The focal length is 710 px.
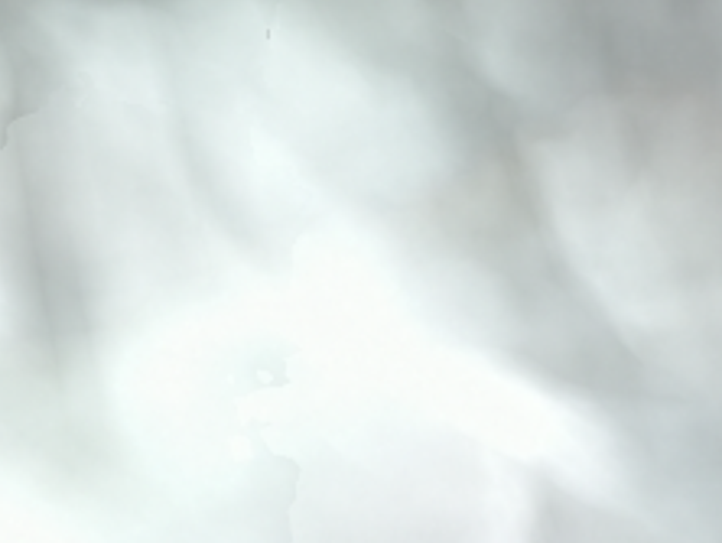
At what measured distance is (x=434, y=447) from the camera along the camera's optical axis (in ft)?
0.374

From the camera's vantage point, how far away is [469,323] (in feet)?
0.398

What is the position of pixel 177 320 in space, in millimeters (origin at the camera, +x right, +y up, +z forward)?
(-32, -9, 121)

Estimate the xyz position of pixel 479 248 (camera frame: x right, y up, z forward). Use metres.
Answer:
(0.018, 0.003, 0.129)

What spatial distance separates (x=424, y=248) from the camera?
12.5 cm

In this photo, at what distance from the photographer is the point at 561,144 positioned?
143mm

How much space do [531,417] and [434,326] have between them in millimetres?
20

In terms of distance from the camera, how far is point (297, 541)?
0.337 feet

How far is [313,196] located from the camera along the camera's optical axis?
131 mm

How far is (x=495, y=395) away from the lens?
0.385 ft

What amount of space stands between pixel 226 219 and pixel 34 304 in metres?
0.038

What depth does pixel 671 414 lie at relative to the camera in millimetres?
126

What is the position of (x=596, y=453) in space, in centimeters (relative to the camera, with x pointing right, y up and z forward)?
(3.4, -2.8, 11.8)

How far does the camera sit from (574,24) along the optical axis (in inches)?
5.86

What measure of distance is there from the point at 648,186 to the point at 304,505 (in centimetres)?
8.4
